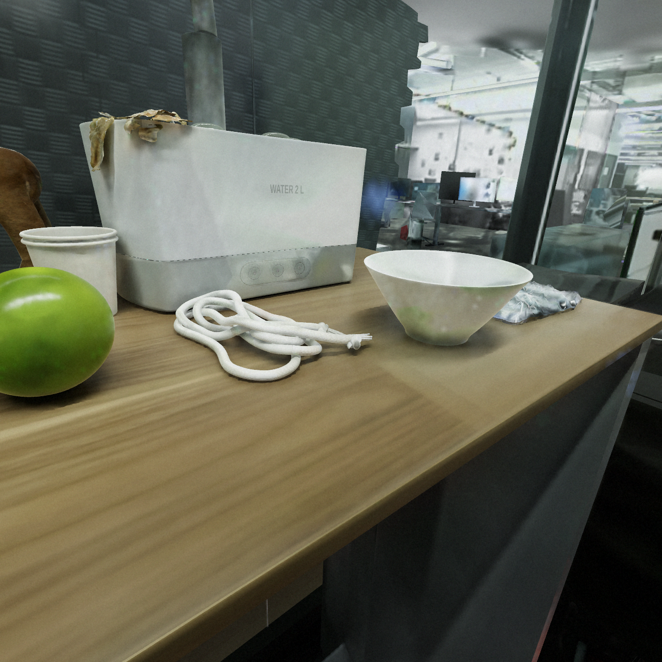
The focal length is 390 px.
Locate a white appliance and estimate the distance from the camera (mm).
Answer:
[243, 223], 341 mm

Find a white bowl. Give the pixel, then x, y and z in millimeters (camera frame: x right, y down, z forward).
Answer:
[434,297], at (67, -21, 253)

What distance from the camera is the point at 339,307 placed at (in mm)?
368

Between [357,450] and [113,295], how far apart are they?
24.6cm

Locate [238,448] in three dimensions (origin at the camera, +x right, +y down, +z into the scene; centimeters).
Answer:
(-4.1, 5.2, 17.2)

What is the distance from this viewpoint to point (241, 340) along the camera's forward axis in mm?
286

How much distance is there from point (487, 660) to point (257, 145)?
750 millimetres

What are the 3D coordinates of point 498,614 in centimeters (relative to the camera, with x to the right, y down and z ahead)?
(23.3, 39.5, 54.8)

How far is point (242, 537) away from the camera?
13.1cm

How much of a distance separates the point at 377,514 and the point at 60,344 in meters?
0.158

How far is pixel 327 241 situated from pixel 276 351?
0.198m

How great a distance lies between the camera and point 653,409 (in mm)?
449

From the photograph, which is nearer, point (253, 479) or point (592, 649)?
point (253, 479)

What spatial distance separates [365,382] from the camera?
234 millimetres

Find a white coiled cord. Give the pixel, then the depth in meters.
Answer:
[295, 337], 0.252 meters

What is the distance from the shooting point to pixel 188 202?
12.02 inches

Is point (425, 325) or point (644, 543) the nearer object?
point (425, 325)

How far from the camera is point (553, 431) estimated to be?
0.437 metres

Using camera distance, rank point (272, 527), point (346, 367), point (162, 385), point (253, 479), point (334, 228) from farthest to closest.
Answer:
1. point (334, 228)
2. point (346, 367)
3. point (162, 385)
4. point (253, 479)
5. point (272, 527)

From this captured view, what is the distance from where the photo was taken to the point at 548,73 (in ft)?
3.654
